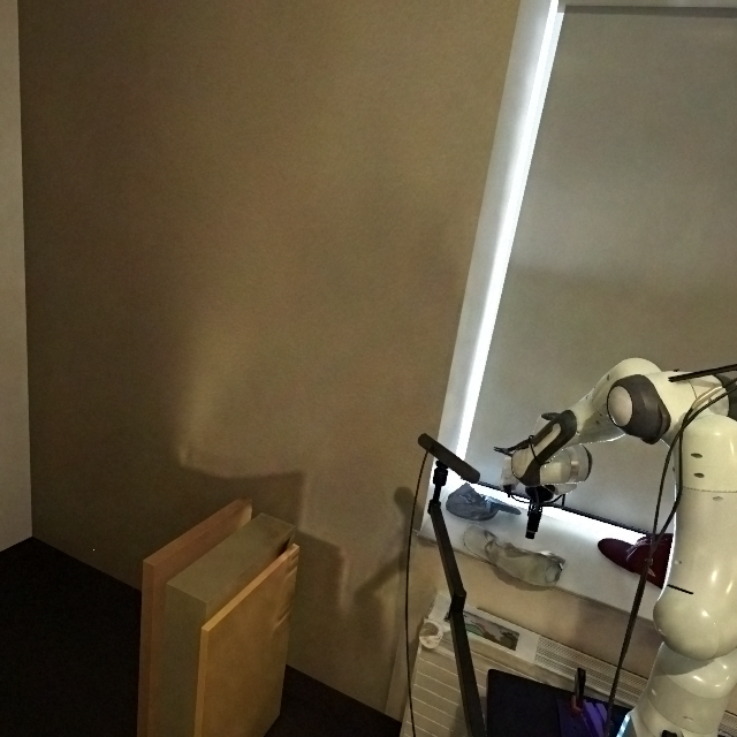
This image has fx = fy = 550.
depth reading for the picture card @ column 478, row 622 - 153 centimeters
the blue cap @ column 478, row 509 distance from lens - 167 centimeters
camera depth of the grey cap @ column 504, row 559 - 150 centimeters
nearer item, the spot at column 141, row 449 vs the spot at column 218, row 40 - The spot at column 218, row 40
